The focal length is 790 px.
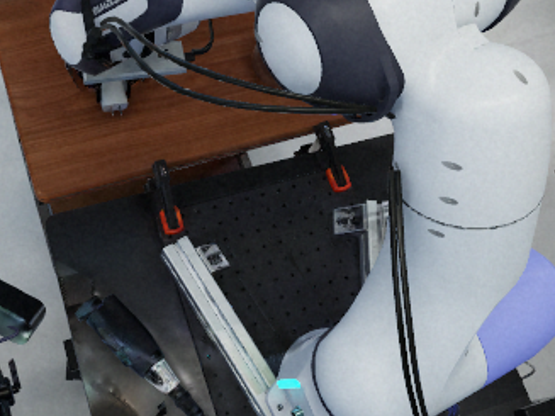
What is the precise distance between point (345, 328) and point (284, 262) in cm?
45.1

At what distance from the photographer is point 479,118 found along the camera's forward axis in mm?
532

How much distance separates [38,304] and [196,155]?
0.49m

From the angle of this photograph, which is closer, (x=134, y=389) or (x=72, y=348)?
(x=134, y=389)

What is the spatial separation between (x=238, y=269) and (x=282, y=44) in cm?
63.7

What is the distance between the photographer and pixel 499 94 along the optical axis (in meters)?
0.53

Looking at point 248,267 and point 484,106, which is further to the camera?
point 248,267

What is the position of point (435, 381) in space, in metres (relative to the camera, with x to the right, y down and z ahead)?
(0.127, 0.141, 0.678)

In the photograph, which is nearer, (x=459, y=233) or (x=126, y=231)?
(x=459, y=233)

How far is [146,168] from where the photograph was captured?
44.89 inches

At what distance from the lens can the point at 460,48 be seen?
1.809 feet

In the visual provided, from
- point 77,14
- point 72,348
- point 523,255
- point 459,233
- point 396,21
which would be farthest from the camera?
point 72,348

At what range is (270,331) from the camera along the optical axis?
1113 mm

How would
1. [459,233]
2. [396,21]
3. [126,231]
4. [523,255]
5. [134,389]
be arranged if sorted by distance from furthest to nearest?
[126,231] > [134,389] > [523,255] > [459,233] > [396,21]

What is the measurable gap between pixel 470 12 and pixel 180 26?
408mm

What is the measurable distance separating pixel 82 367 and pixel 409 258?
0.58 m

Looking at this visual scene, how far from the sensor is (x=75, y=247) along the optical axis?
3.594 ft

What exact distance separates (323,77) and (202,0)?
0.21 meters

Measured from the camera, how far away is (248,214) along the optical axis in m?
1.16

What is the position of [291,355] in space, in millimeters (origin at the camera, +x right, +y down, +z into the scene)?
(15, 190, 1041)

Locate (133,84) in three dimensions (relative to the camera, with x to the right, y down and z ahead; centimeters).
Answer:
(-21.2, -18.2, 113.0)

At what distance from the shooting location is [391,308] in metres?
0.67

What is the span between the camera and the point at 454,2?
1.790ft
